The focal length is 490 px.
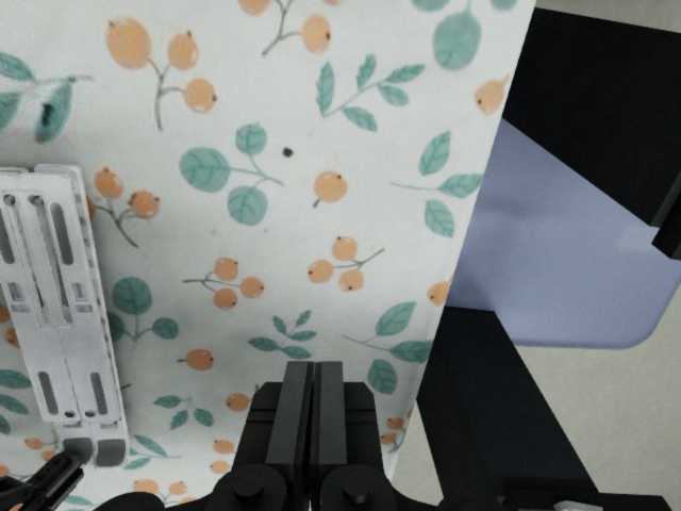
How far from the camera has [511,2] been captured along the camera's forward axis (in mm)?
308

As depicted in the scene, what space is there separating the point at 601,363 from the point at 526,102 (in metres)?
1.179

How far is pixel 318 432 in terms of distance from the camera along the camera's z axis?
0.095m

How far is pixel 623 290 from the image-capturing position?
0.933 m

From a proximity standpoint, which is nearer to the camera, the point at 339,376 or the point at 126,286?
the point at 339,376

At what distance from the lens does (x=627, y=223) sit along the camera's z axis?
2.813 ft

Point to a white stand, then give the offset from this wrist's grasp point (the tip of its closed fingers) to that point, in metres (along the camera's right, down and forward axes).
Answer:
(36, 240), offset (-0.198, -0.048, 0.212)

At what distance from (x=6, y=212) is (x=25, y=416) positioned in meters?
0.232

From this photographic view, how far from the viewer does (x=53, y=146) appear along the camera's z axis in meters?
0.330

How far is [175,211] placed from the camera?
361mm

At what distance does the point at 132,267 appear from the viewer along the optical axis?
382 millimetres

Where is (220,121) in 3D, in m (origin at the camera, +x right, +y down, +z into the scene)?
(-0.080, -0.090, 0.331)

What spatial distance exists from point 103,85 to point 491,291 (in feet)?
2.473

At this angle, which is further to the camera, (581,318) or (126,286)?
(581,318)

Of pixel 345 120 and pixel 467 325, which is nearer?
pixel 345 120

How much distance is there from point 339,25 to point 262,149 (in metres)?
0.095

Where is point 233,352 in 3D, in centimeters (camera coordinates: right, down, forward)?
(-9.4, 8.6, 43.3)

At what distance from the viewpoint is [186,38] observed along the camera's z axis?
30.4 centimetres
